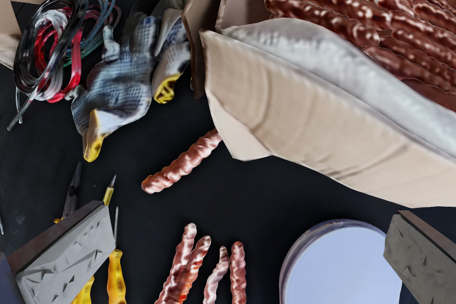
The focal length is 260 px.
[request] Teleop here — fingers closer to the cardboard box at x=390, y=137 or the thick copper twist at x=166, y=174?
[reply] That's the cardboard box.
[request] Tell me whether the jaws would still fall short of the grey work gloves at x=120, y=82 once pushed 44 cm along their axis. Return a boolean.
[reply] false
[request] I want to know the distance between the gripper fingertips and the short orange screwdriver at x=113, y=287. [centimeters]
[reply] Distance is 26.7 cm.
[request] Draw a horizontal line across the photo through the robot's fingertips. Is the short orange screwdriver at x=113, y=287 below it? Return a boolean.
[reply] True.
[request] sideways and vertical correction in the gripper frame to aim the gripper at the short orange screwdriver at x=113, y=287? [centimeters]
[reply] In the end effector's frame, pointing the fingers straight at the short orange screwdriver at x=113, y=287 calls for a shift of 15.9 cm to the left and 15.9 cm down.
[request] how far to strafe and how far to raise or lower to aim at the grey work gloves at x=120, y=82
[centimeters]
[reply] Just 16.8 cm to the left and 7.4 cm up.
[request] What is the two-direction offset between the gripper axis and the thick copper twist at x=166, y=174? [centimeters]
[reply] The sideways and vertical offset from the gripper's axis to the thick copper twist at x=166, y=174 is 9.0 cm to the left and 3.6 cm down.
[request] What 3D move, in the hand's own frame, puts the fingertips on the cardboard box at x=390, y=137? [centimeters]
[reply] Measured from the fingertips in the gripper frame, the cardboard box at x=390, y=137 lies 6.9 cm to the right, 2.4 cm up and 5.1 cm forward.
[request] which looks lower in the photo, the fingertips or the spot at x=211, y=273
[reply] The spot at x=211, y=273 is lower in the photo.
